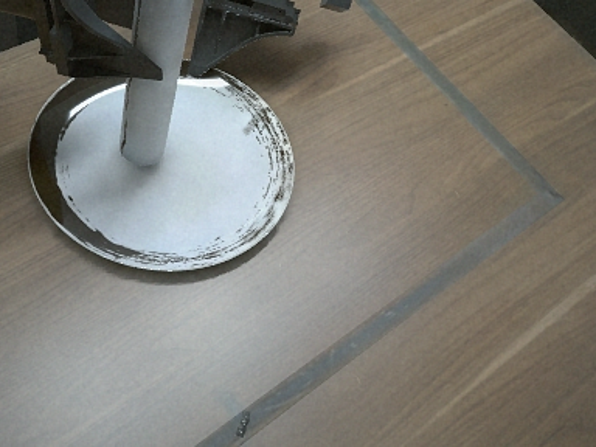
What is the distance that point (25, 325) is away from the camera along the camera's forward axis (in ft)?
2.370

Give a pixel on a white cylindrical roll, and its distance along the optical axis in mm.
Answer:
(152,110), 756 mm

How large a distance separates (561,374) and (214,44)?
49.1 centimetres

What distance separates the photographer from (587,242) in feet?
2.969

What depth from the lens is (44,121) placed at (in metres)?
0.822

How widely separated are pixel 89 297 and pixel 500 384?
394mm

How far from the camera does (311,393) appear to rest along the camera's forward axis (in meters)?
0.745

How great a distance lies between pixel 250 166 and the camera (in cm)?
85.9

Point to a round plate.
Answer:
(218, 218)

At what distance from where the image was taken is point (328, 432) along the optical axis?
2.393 ft

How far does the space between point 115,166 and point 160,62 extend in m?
0.160

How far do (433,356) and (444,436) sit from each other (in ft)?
0.257

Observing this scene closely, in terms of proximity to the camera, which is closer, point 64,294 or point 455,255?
point 64,294

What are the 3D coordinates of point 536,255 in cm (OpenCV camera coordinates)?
(25.4, 3.4, 88.1)

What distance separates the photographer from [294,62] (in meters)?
0.953

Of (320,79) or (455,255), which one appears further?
(320,79)

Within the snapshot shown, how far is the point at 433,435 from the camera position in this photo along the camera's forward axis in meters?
0.749

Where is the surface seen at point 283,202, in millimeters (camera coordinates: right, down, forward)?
(-15, -21, 830)

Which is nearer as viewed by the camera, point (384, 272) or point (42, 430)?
point (42, 430)
